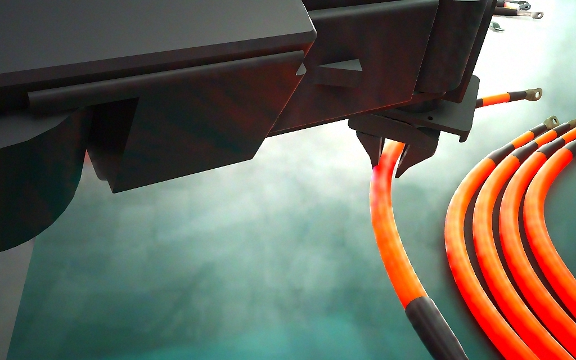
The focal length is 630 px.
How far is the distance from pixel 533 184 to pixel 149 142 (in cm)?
52.4

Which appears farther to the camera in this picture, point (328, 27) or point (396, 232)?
point (396, 232)

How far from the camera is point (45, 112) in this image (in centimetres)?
20.8

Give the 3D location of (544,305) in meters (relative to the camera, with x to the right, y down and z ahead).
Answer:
(0.205, 0.100, 0.503)

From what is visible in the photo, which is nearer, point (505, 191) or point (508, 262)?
point (508, 262)

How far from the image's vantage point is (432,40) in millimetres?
357

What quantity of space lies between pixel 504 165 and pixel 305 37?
1.728ft

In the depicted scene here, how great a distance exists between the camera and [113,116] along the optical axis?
25.7cm

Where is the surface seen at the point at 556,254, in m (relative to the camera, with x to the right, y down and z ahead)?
(0.238, 0.066, 0.559)

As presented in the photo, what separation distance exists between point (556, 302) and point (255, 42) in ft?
1.251

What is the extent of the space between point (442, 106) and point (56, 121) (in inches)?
13.08

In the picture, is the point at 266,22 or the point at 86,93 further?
the point at 266,22

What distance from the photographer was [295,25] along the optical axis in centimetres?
24.9

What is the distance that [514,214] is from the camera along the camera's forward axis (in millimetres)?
628

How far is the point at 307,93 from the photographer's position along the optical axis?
0.316 meters

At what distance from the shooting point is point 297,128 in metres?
0.337

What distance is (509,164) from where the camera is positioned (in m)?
0.720
